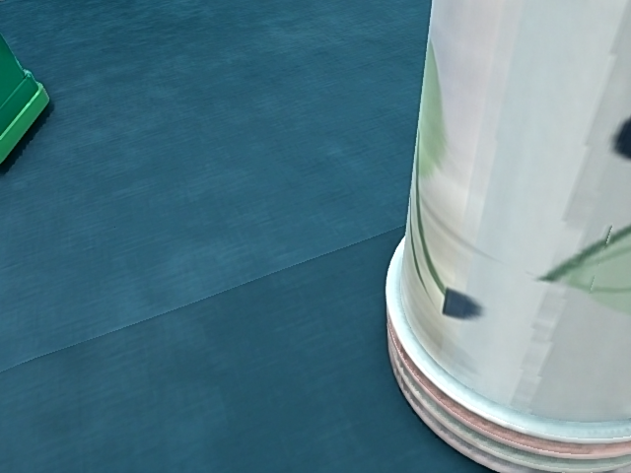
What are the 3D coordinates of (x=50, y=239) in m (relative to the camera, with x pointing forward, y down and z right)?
(0.189, 0.001, -0.098)

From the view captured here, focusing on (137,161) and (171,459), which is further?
(137,161)

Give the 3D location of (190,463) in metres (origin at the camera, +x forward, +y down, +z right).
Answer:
(0.121, 0.054, -0.030)

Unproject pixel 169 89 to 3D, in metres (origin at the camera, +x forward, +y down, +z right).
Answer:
(0.266, -0.077, -0.076)

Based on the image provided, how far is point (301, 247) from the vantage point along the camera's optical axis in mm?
170

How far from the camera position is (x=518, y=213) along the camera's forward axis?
2.84 inches

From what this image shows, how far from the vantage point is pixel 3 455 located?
12.9 centimetres

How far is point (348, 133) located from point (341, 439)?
5.19 inches

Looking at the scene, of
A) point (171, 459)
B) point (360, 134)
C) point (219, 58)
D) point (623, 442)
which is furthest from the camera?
point (219, 58)

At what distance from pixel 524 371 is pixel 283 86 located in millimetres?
198

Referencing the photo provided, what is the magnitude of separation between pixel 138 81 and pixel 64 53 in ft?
0.26

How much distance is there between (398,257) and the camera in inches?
5.04

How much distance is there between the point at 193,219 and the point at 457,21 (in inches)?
5.42

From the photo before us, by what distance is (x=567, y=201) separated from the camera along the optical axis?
0.219 ft

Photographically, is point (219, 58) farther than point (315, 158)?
Yes

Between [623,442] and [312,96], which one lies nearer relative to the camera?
[623,442]

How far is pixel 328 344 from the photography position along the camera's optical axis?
14.1 cm

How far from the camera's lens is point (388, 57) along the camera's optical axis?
0.859 feet

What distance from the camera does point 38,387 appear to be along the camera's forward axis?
142 millimetres

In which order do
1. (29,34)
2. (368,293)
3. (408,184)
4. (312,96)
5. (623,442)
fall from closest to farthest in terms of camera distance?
(623,442) → (368,293) → (408,184) → (312,96) → (29,34)

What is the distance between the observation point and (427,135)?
0.08m

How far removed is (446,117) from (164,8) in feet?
1.12

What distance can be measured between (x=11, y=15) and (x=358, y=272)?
0.38 meters
